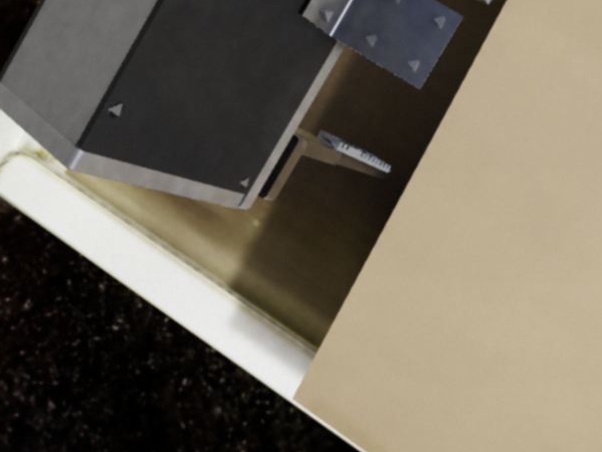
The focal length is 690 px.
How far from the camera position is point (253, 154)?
0.763 feet

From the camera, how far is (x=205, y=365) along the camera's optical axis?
1282mm

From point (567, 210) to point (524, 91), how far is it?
0.059 metres

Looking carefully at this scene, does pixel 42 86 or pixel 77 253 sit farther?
pixel 77 253

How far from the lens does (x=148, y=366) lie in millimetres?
1306

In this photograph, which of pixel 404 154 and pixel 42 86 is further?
pixel 404 154

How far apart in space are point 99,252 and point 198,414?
87.4cm

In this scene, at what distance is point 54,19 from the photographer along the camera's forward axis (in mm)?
195

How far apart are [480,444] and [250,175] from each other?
0.177 metres

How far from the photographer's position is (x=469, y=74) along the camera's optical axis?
0.323 metres

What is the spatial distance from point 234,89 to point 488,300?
0.566ft

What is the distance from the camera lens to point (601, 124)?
0.303 metres

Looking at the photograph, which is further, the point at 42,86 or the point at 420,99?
the point at 420,99

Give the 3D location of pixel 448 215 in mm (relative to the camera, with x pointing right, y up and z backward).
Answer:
(70, 5, -326)

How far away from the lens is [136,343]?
51.83 inches

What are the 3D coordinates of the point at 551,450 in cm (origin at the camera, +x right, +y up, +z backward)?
(11.4, -10.2, -31.2)

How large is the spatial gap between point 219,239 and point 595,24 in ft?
0.843

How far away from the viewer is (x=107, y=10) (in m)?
0.184

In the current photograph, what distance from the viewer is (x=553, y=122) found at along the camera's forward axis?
0.310 m

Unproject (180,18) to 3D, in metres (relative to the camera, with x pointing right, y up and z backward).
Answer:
(-0.031, 0.054, -0.181)

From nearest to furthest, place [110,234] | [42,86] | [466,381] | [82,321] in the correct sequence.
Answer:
1. [42,86]
2. [466,381]
3. [110,234]
4. [82,321]

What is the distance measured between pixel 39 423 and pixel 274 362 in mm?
1055

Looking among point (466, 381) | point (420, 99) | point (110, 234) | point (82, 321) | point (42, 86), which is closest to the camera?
point (42, 86)
